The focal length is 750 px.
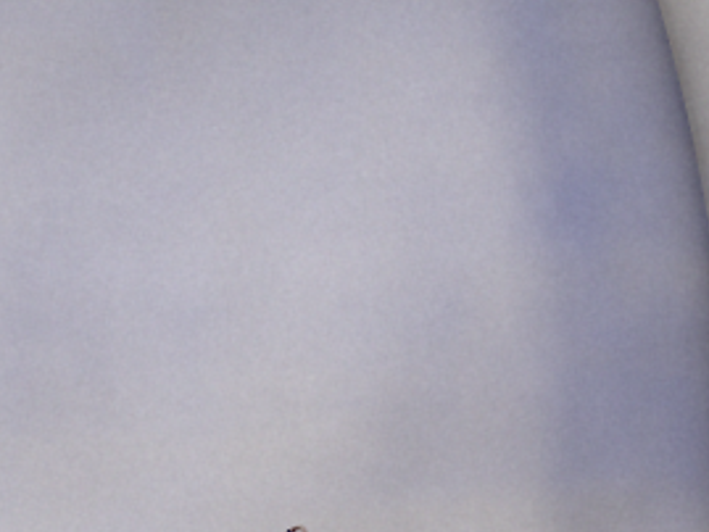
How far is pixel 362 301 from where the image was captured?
0.589 feet

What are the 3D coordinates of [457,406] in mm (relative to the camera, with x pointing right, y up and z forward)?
(25, -34, 178)

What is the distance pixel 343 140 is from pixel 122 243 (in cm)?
6.1

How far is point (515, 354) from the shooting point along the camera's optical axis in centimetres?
18.3

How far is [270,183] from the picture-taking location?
182 mm

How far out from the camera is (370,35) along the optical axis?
0.643 feet

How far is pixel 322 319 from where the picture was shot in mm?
177

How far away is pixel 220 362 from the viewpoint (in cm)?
17.1

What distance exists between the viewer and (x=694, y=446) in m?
0.186

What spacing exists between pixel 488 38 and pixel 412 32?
2.2 centimetres

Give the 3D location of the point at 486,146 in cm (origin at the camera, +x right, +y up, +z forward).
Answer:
(3.5, 3.1, 19.4)

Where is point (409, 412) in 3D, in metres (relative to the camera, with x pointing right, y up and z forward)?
(0.014, -0.034, 0.176)

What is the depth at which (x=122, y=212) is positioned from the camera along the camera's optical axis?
174 millimetres

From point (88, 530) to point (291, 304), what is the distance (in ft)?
0.234

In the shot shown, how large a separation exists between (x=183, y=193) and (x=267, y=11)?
56 millimetres

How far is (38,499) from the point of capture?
157mm
